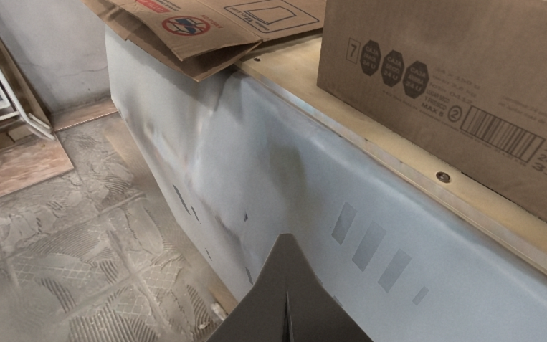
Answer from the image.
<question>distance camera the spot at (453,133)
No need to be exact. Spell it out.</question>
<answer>thirty-two centimetres</answer>
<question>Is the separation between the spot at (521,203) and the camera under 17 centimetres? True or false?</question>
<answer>false</answer>
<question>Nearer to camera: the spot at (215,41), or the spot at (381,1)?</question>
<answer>the spot at (381,1)</answer>
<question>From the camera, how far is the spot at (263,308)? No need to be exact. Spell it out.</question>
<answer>six centimetres</answer>
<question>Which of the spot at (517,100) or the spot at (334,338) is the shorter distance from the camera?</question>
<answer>the spot at (334,338)</answer>
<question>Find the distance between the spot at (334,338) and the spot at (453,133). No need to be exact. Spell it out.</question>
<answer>thirty-two centimetres</answer>
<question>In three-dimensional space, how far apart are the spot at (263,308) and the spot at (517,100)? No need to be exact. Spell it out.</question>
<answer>thirty centimetres</answer>
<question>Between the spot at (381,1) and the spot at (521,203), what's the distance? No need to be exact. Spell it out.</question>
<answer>twenty-three centimetres</answer>
